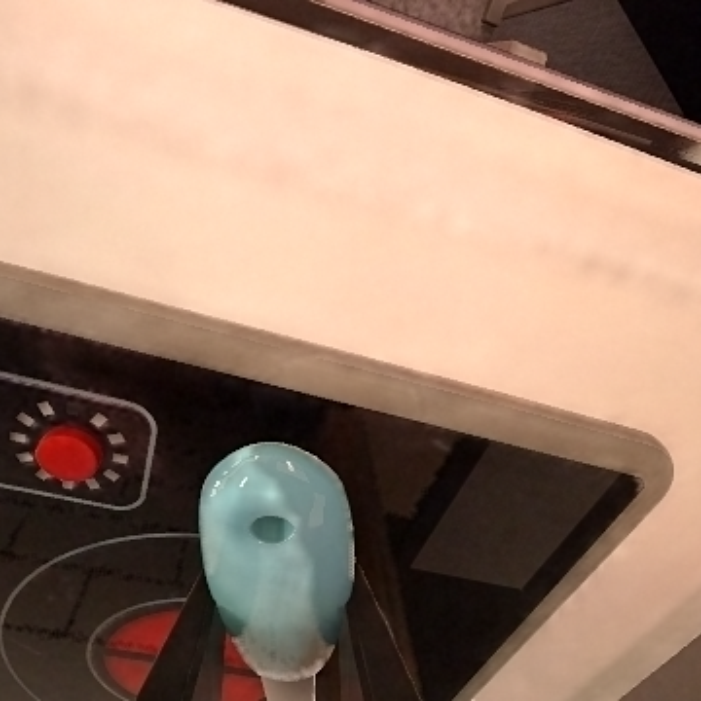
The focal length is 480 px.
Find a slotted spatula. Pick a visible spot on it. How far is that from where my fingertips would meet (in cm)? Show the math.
Where the fingertips would meet: at (287, 595), depth ≈ 7.4 cm
Slotted spatula: at (261, 528), depth ≈ 5.4 cm
Ahead = object depth − fingertip depth = 5.4 − 7.4 = -2.0 cm
Right of the fingertips ≈ -0.3 cm
Down from the fingertips ≈ -1.7 cm
Total distance = √(ahead² + right² + down²) = √((-2.0)² + (-0.3)² + (-1.7)²) = 2.6 cm
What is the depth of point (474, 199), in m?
0.075
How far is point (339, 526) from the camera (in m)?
0.054
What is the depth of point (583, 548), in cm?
10.9
